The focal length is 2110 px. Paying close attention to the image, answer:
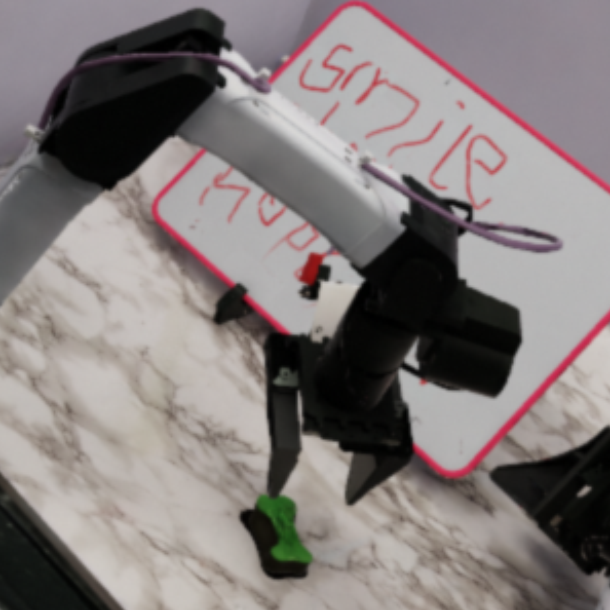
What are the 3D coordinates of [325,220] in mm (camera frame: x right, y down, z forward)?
(15, -60, 1507)

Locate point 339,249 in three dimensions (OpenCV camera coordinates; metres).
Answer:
(0.025, -0.040, 1.519)

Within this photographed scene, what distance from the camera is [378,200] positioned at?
4.916 feet

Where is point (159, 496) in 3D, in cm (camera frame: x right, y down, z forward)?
(-12.1, 15.8, 175.0)

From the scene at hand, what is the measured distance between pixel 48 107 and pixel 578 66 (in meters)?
0.783

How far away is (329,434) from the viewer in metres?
1.629

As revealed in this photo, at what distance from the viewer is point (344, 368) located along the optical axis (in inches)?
63.20

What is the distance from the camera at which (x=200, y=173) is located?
2.010 m

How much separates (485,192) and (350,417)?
0.365m

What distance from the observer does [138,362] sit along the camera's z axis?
187.2 cm

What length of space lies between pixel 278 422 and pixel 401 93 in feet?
1.511

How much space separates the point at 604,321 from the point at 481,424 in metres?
0.139

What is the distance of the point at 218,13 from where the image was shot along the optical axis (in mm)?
2216

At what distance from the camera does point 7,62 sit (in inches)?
79.27

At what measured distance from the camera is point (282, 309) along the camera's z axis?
1.934 meters

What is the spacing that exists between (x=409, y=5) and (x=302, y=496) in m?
0.653

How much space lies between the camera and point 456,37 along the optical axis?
7.228 ft

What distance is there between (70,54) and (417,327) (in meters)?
0.655
